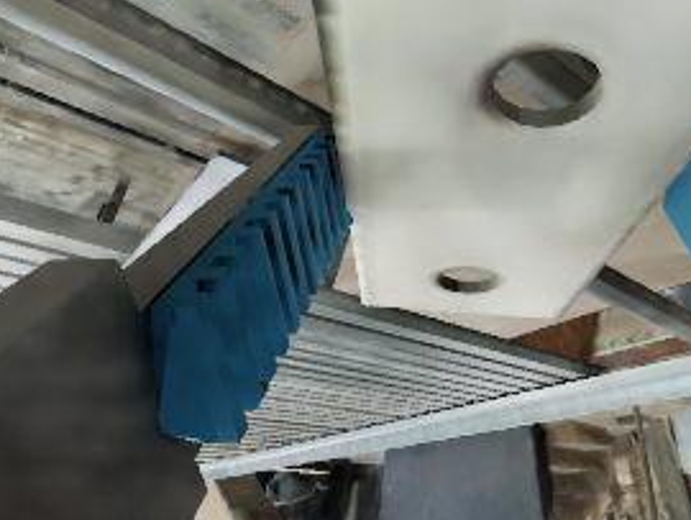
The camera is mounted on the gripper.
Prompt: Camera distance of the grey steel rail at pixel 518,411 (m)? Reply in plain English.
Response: The estimated depth of the grey steel rail at pixel 518,411 from the camera is 0.409 m.

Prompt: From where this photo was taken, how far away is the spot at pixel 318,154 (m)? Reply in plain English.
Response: The spot at pixel 318,154 sits 0.079 m from the camera.

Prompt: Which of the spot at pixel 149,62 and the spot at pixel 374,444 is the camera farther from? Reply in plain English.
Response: Of the two, the spot at pixel 149,62 and the spot at pixel 374,444, the farther is the spot at pixel 374,444.

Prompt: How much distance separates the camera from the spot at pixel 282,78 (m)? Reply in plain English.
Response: The estimated depth of the spot at pixel 282,78 from the camera is 1.370 m.

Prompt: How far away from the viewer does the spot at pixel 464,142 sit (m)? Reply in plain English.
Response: From where the picture was taken, the spot at pixel 464,142 is about 0.070 m away.

